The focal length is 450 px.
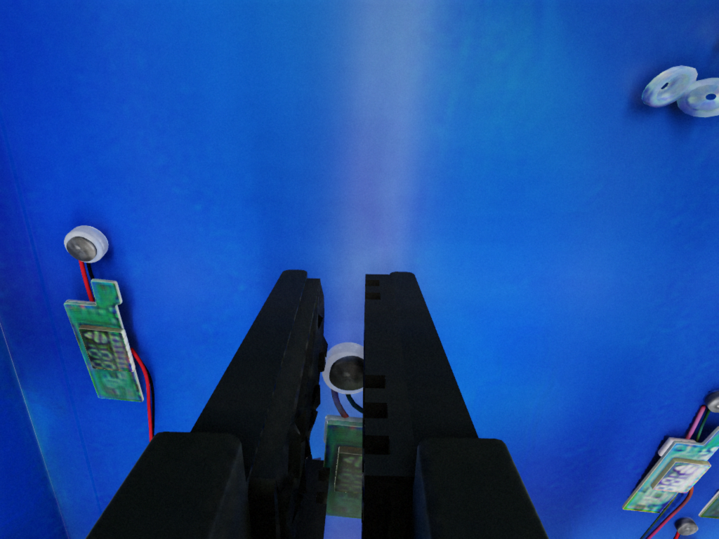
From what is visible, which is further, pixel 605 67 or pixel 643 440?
pixel 643 440

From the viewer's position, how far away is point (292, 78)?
0.086 m

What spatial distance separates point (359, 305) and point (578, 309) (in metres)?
0.053

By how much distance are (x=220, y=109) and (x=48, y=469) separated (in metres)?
0.129

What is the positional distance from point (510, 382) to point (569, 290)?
30 millimetres

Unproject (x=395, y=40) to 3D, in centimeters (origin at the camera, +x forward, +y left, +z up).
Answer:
(8.3, -0.7, 4.2)

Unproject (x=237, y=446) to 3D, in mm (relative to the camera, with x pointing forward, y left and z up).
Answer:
(30, 8, -12)

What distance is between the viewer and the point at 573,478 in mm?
137

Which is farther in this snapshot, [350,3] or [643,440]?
[643,440]

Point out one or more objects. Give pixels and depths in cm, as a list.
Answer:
- green circuit board [691, 466]: 12.7 cm

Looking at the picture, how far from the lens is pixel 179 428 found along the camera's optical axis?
131 millimetres

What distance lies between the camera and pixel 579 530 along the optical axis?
14.9 centimetres

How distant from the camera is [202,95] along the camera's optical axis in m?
0.088

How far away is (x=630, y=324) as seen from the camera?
0.361 feet

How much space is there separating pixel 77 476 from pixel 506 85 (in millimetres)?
165

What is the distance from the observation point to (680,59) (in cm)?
8.2

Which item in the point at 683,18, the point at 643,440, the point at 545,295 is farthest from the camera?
the point at 643,440

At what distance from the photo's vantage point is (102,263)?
0.106 metres
